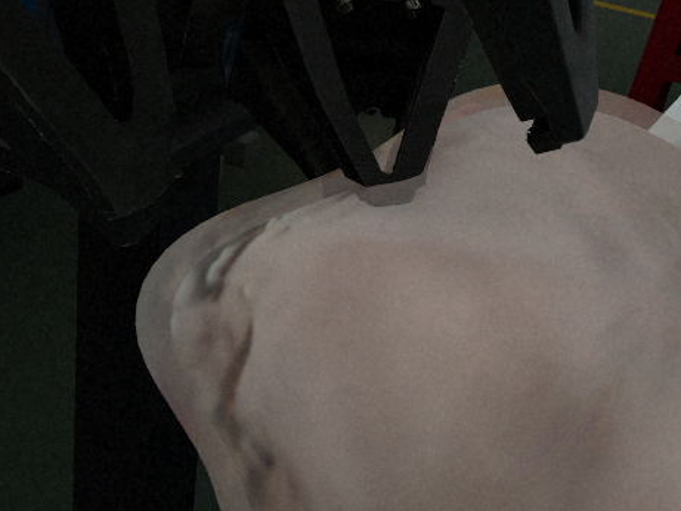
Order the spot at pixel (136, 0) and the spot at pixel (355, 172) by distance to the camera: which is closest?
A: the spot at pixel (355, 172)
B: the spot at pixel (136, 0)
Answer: B
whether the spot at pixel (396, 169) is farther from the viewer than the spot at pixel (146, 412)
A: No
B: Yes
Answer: A
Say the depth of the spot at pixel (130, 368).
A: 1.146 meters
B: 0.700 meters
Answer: B
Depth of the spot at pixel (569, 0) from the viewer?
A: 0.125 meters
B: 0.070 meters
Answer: A
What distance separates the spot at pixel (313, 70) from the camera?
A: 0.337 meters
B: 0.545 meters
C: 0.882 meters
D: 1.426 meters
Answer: A
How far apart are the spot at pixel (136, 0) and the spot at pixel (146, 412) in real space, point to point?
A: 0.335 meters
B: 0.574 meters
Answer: B
